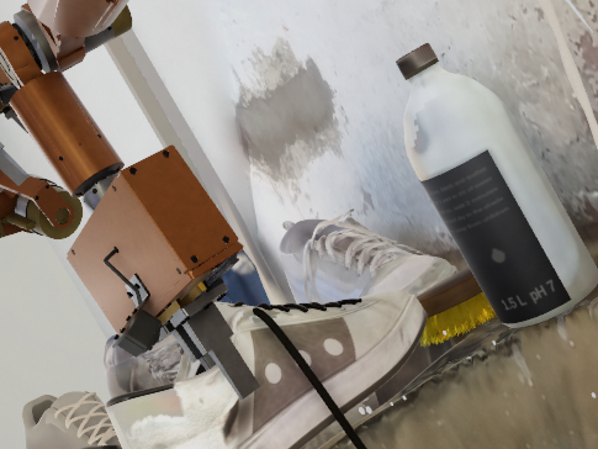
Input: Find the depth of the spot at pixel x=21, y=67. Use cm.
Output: about 67 cm
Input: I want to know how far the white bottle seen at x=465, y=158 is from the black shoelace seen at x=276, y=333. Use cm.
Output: about 21 cm
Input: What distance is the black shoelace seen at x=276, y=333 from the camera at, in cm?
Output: about 68 cm
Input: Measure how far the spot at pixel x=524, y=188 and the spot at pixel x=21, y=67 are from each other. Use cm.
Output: about 40 cm
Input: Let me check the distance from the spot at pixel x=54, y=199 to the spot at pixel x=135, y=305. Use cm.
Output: about 48 cm
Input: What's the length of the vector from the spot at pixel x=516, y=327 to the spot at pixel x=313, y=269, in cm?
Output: about 33 cm
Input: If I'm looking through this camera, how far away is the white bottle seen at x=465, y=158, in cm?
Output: about 76 cm
